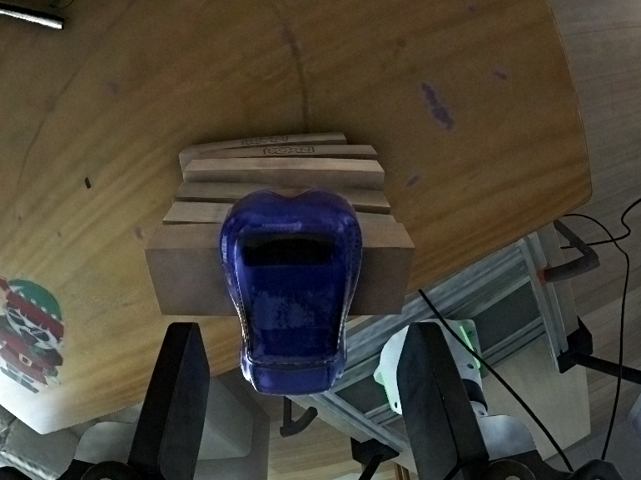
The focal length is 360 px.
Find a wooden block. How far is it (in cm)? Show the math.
Position in the image: (220, 170)
Opposite edges: (187, 165), (384, 176)
Size in pixels = √((384 - 187)² + (176 - 165)²) = 197 px
True size ≈ 7.5 cm
Distance from the camera = focal length · true size / size in pixels = 360 · 7.5 / 197 = 13.7 cm
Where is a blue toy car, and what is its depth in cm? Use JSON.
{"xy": [296, 249], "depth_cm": 7.2}
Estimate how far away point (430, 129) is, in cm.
15.8
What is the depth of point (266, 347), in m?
0.085
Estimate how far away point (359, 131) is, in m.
0.160
